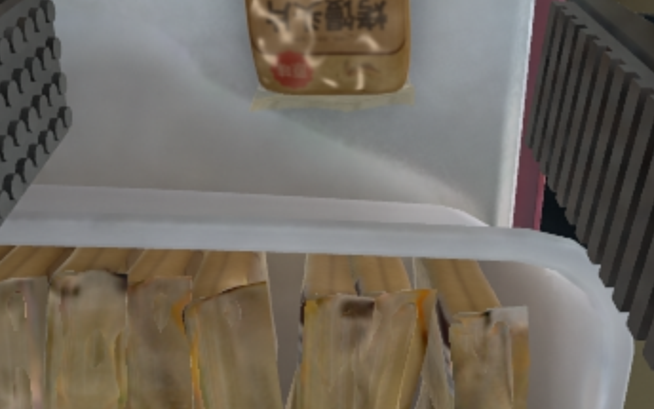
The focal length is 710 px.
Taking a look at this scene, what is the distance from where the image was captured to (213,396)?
7.90 inches

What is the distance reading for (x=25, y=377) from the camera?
20.5cm

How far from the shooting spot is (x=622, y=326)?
7.25 inches

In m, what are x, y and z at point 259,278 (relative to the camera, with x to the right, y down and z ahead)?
(-0.022, 0.024, 0.231)

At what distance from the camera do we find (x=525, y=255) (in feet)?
0.582

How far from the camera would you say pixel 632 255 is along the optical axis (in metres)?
0.071

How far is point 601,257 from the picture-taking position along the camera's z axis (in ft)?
0.261

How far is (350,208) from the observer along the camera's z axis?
0.235 metres

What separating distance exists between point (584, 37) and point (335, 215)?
0.141 m

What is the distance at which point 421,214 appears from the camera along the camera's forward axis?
23.3cm

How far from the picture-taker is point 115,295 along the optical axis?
0.638 feet

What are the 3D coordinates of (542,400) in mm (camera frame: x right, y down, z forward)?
(68, 61, 222)

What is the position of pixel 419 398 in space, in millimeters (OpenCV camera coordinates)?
(36, 76, 278)
